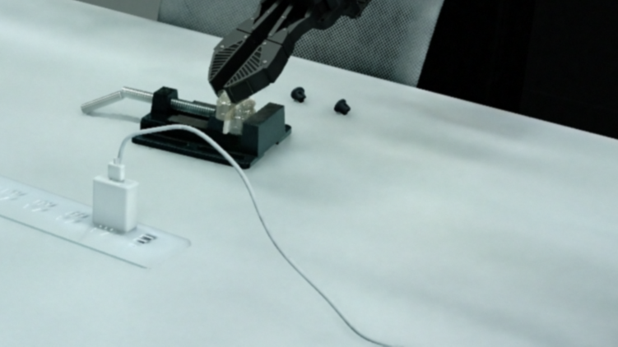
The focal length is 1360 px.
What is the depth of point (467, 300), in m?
1.282
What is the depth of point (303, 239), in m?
1.377
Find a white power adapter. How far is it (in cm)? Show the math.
Position in the image: (111, 208)
Edges: (93, 202), (138, 203)
Apparent size = √((138 − 93)² + (203 − 202)²) = 45 px
True size ≈ 4.5 cm
Distance = focal length × true size ÷ apparent size = 1360 × 4.5 ÷ 45 = 136.0 cm
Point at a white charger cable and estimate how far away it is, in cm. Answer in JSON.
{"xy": [113, 168], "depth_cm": 134.2}
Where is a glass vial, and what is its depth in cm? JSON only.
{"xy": [229, 113], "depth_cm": 147.3}
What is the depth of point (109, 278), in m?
1.274
